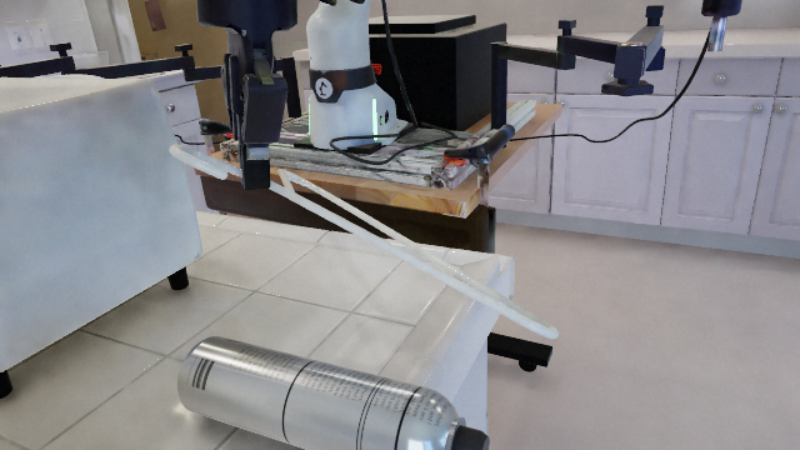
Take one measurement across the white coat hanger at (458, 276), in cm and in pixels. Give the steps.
Physical span: about 27.8 cm
Edges: (281, 180), (558, 331)
Span in pixels = sqrt((558 - 281)^2 + (331 - 180)^2) = 315 px
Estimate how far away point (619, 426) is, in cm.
155.1
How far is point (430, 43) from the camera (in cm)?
113.5
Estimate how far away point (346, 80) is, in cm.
96.1
